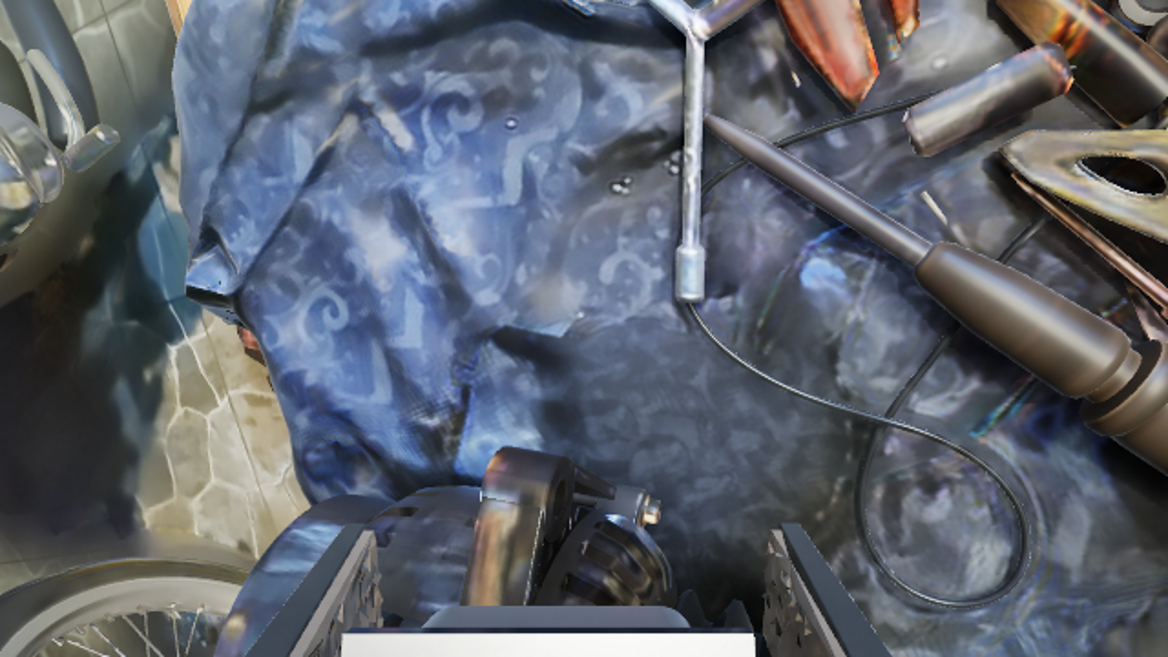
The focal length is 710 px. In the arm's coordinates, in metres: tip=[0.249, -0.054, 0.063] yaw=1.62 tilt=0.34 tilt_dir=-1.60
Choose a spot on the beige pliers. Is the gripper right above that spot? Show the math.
Beige pliers: pixel (1033, 157)
Spot straight below the gripper: (697, 394)
Gap right in the image ~ 0.099 m
Gap up in the image ~ 0.087 m
Image right, in the arm's axes = (cos(yaw), sin(yaw)) = (cos(1.62), sin(1.62)) = (-0.049, 0.999)
Image up, in the arm's axes = (-sin(yaw), cos(yaw)) = (-0.999, -0.049)
Move = gap right * image right + gap up * image up = 0.099 * (-0.049, 0.999) + 0.087 * (-0.999, -0.049) = (-0.092, 0.095) m
Target = tip + move = (0.249, -0.054) + (-0.092, 0.095) = (0.157, 0.041) m
Length of the move = sqrt((-0.092)**2 + 0.095**2) = 0.132 m
Lined up (within 0.02 m)? 0.132 >= 0.02, so no
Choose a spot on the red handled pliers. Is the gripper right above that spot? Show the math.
Red handled pliers: pixel (809, 24)
Spot straight below the gripper: (697, 394)
Gap right in the image ~ 0.034 m
Gap up in the image ~ 0.128 m
Image right, in the arm's axes = (cos(yaw), sin(yaw)) = (cos(1.62), sin(1.62)) = (-0.049, 0.999)
Image up, in the arm's axes = (-sin(yaw), cos(yaw)) = (-0.999, -0.049)
Move = gap right * image right + gap up * image up = 0.034 * (-0.049, 0.999) + 0.128 * (-0.999, -0.049) = (-0.130, 0.028) m
Target = tip + move = (0.249, -0.054) + (-0.130, 0.028) = (0.119, -0.026) m
Length of the move = sqrt((-0.130)**2 + 0.028**2) = 0.133 m
Lined up (within 0.02 m)? 0.133 >= 0.02, so no
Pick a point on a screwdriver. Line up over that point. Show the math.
Screwdriver: pixel (999, 316)
Spot straight below the gripper: (697, 394)
Gap right in the image ~ 0.094 m
Gap up in the image ~ 0.041 m
Image right, in the arm's axes = (cos(yaw), sin(yaw)) = (cos(1.62), sin(1.62)) = (-0.049, 0.999)
Image up, in the arm's axes = (-sin(yaw), cos(yaw)) = (-0.999, -0.049)
Move = gap right * image right + gap up * image up = 0.094 * (-0.049, 0.999) + 0.041 * (-0.999, -0.049) = (-0.046, 0.092) m
Target = tip + move = (0.249, -0.054) + (-0.046, 0.092) = (0.203, 0.038) m
Length of the move = sqrt((-0.046)**2 + 0.092**2) = 0.103 m
Already lined up (within 0.02 m)? 0.103 >= 0.02, so no
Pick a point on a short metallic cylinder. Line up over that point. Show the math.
Short metallic cylinder: pixel (966, 101)
Spot straight below the gripper: (697, 394)
Gap right in the image ~ 0.079 m
Gap up in the image ~ 0.103 m
Image right, in the arm's axes = (cos(yaw), sin(yaw)) = (cos(1.62), sin(1.62)) = (-0.049, 0.999)
Image up, in the arm's axes = (-sin(yaw), cos(yaw)) = (-0.999, -0.049)
Move = gap right * image right + gap up * image up = 0.079 * (-0.049, 0.999) + 0.103 * (-0.999, -0.049) = (-0.107, 0.074) m
Target = tip + move = (0.249, -0.054) + (-0.107, 0.074) = (0.142, 0.020) m
Length of the move = sqrt((-0.107)**2 + 0.074**2) = 0.130 m
Already lined up (within 0.02 m)? 0.130 >= 0.02, so no
